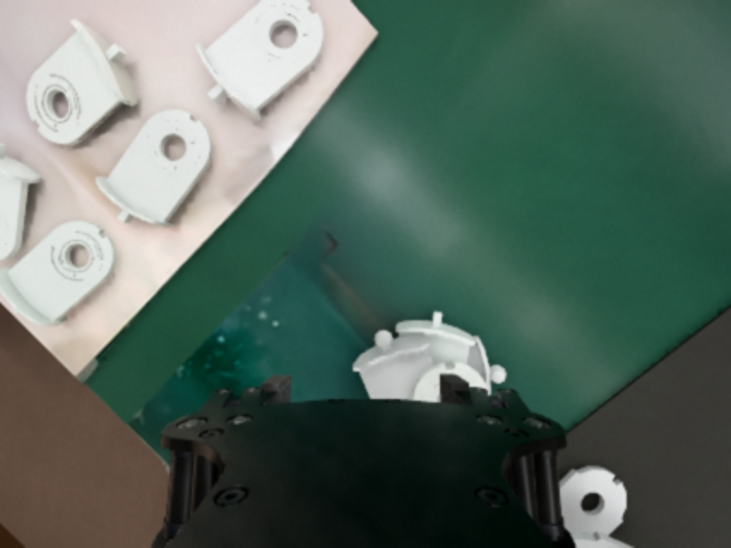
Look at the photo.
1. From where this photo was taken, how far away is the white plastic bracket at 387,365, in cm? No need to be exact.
Roughly 21 centimeters
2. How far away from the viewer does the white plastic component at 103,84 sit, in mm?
Roughly 208 millimeters
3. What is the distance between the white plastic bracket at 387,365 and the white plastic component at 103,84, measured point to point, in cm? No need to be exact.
Roughly 29 centimeters
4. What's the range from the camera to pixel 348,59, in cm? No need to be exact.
Roughly 21 centimeters
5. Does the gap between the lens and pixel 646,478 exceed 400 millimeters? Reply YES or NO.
NO
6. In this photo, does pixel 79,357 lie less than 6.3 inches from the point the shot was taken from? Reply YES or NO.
NO
